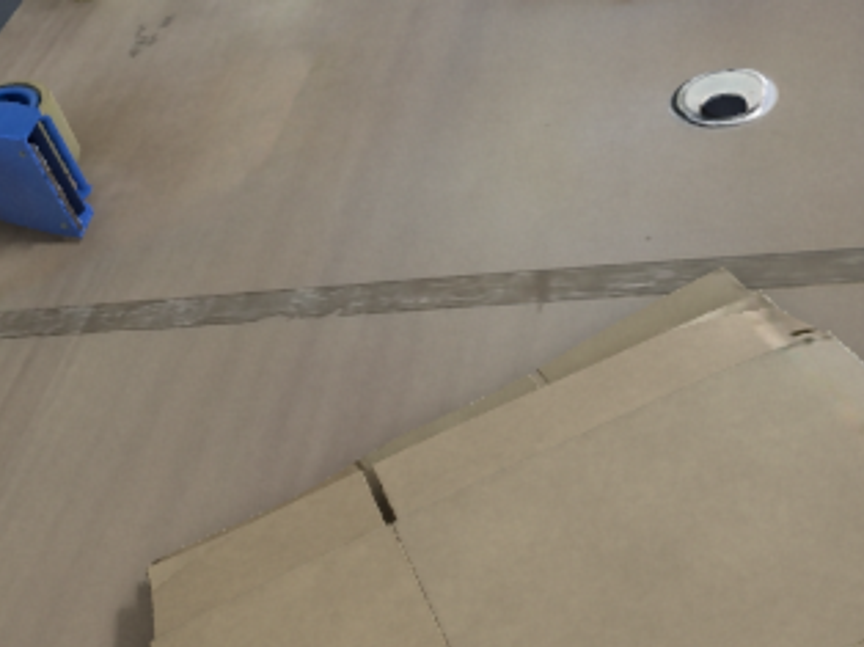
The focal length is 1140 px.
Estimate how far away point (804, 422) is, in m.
0.447
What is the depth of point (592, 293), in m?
0.582
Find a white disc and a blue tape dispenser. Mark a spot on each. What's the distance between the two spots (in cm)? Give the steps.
White disc: at (692, 92), depth ≈ 67.5 cm
Blue tape dispenser: at (26, 130), depth ≈ 67.5 cm
Gap in the image plane ≈ 39.4 cm
Depth gap = 67.5 − 67.5 = 0.0 cm
Straight-line distance = √(gap in the image plane² + depth gap²) = √(39.4² + 0.0²) = 39.4 cm
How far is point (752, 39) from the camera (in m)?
0.704
